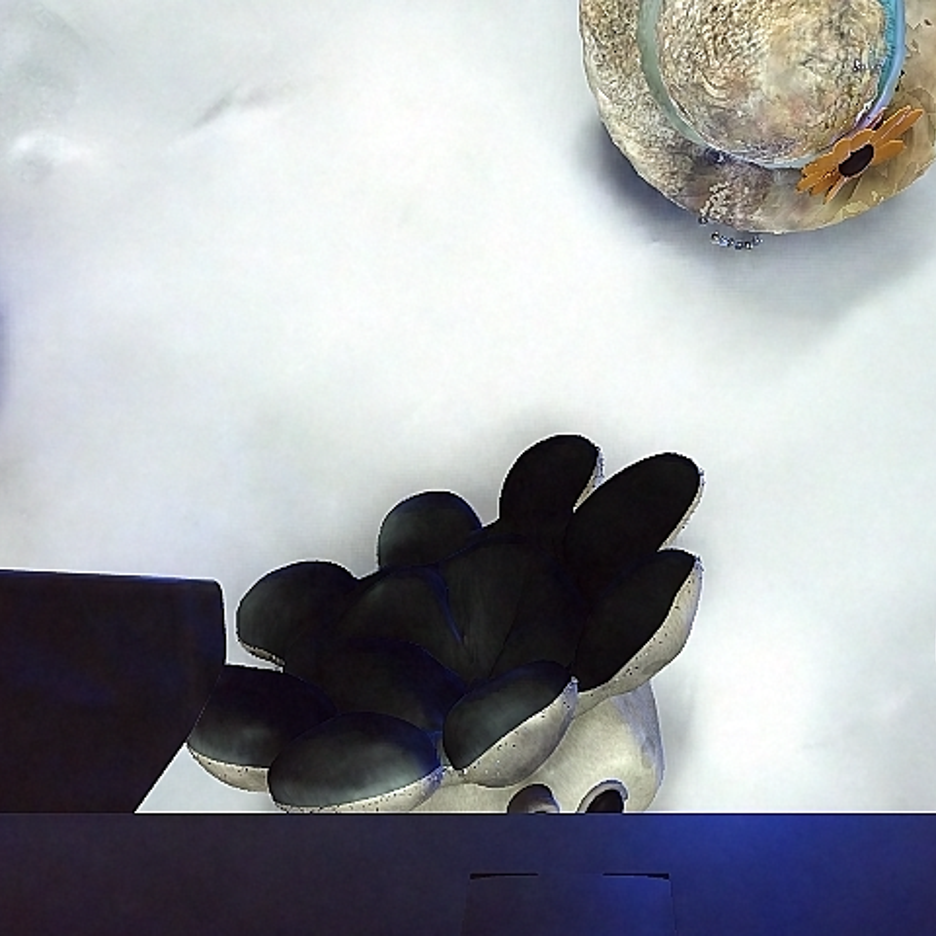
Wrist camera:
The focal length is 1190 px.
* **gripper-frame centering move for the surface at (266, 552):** Left by 6.4cm, down by 2.3cm.
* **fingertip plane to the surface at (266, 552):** 9.6cm.
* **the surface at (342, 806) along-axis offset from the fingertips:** 1.4cm.
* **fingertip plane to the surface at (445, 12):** 13.9cm.
